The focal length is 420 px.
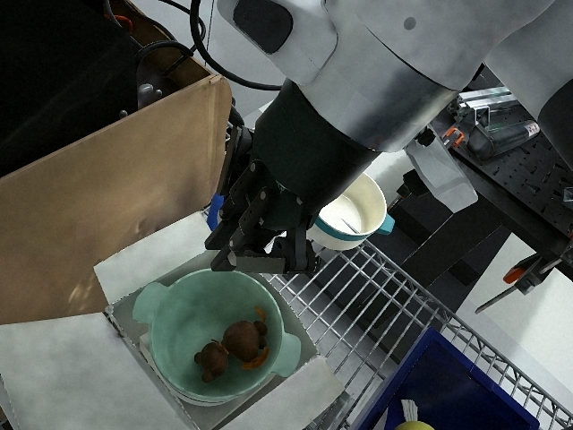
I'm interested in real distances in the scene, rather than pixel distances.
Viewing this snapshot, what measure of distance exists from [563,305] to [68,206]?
184.4 centimetres

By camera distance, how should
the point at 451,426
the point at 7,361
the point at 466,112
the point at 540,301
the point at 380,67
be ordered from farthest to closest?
the point at 540,301 → the point at 466,112 → the point at 451,426 → the point at 7,361 → the point at 380,67

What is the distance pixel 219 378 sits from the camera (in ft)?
1.320

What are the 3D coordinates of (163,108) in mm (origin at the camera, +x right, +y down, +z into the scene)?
(-121, -104, 415)

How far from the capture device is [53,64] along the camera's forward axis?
32.6cm

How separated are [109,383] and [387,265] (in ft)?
4.002

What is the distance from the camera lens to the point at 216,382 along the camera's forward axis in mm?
399

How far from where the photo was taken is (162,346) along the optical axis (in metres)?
0.397

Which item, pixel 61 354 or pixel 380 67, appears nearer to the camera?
pixel 380 67

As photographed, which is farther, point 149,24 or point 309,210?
point 149,24

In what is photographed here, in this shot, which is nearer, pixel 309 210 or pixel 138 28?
pixel 309 210

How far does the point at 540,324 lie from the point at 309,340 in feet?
5.003

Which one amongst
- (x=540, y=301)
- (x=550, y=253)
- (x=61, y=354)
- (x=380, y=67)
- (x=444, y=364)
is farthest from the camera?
(x=540, y=301)

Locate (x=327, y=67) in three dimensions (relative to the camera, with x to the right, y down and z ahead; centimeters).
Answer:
(2.0, -7.2, 20.6)

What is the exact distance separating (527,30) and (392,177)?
1635 mm

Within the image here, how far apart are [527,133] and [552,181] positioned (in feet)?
0.328

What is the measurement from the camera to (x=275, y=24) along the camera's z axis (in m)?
0.212

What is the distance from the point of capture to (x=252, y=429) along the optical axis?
1.098 feet

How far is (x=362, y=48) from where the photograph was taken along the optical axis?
193 mm

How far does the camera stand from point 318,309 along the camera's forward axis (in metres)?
1.376

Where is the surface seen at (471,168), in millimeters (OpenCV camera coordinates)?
(330, -82, 756)

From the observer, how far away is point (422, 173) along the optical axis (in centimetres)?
27.6

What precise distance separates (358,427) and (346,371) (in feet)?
3.187
